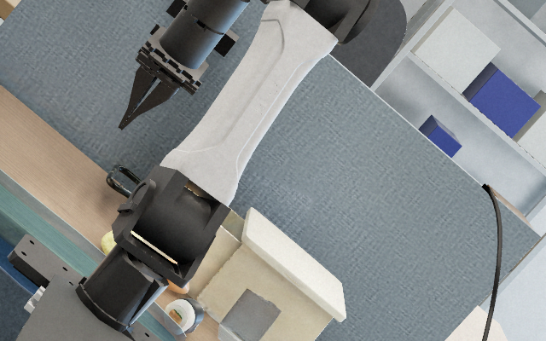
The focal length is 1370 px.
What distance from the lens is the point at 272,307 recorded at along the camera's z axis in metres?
1.57

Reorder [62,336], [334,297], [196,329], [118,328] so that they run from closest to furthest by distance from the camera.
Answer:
[62,336] < [118,328] < [196,329] < [334,297]

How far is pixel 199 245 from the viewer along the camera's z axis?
1.26 meters

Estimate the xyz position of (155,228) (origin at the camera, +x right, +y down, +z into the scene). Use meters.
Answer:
(-0.107, 0.053, 1.247)

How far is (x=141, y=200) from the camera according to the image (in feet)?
4.09

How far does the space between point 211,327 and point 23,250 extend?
343mm

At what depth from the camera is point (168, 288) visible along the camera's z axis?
153.5 cm

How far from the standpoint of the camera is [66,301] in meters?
1.22

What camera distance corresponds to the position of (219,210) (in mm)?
1264

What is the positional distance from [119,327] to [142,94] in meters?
0.40

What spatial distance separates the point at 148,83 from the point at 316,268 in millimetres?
306

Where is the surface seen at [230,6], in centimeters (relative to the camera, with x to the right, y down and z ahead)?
(-4.8, -18.7, 155.4)

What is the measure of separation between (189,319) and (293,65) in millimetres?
307

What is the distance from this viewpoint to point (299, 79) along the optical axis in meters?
1.29

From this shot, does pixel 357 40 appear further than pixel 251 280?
Yes

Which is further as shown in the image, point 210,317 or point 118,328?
point 210,317

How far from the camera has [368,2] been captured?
4.313 ft
